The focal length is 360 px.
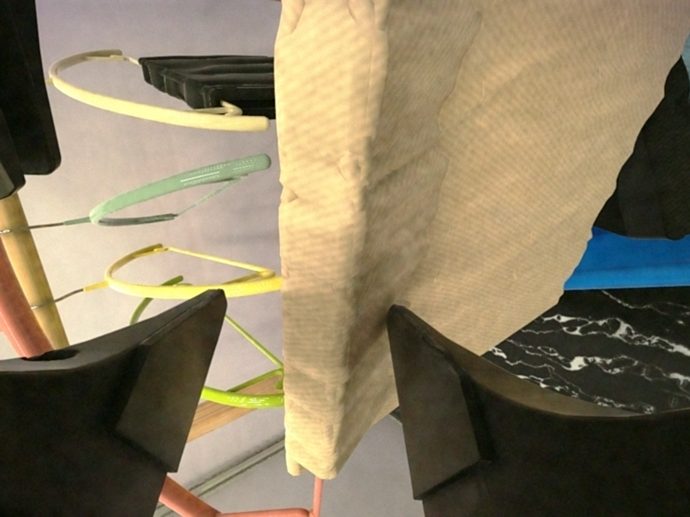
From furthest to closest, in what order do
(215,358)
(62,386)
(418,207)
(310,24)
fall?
(215,358) → (418,207) → (310,24) → (62,386)

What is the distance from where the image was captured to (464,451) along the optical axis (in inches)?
3.07

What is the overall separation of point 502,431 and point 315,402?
8.8 centimetres

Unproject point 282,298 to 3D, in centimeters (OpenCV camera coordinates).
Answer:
(-2.2, 1.4, 12.4)

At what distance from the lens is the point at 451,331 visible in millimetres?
222

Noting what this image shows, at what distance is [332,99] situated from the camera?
8.1 cm

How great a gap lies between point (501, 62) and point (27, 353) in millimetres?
203

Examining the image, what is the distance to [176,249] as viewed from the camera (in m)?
0.539

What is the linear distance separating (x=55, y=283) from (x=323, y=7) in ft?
2.451

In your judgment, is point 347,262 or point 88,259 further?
point 88,259

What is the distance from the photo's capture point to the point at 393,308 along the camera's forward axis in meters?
0.141

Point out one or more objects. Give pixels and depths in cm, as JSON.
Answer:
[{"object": "pale green hanger", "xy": [166, 185], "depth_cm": 25.0}, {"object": "lime green hanger", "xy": [262, 402], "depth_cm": 28.6}, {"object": "cream hanger", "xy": [228, 119], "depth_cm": 27.5}, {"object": "yellow hanger", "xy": [239, 288], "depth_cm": 28.4}]

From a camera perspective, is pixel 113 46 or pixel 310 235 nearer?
pixel 310 235

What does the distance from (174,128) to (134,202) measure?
50.3cm

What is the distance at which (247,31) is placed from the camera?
2.456 feet

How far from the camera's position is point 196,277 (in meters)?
0.748

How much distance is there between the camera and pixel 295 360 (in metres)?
0.136

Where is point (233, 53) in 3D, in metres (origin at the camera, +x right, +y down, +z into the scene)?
(-0.238, -0.432, 0.736)
